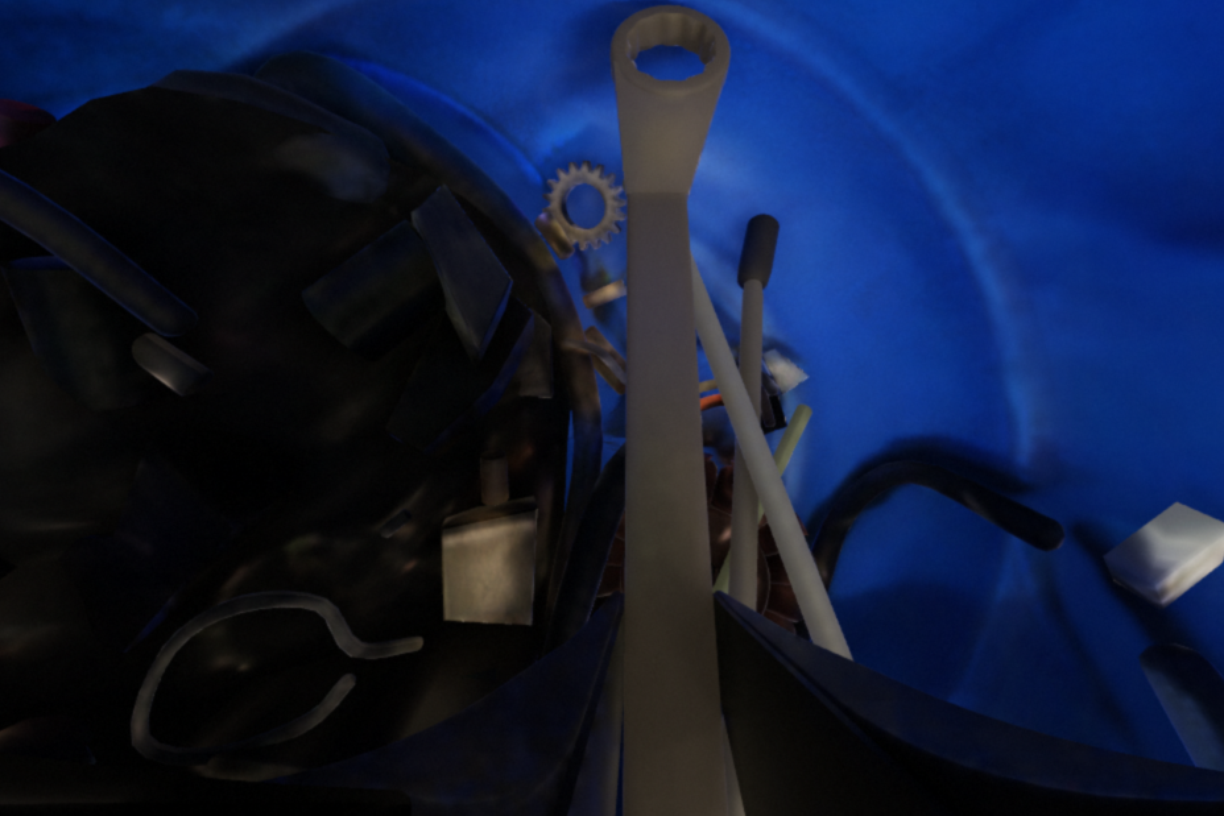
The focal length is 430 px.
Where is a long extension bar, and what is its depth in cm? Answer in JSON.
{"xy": [760, 451], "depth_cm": 15.2}
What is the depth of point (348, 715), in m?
0.119
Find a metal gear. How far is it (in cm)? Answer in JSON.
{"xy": [570, 181], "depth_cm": 21.8}
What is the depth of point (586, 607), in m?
0.133
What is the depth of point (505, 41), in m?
0.175
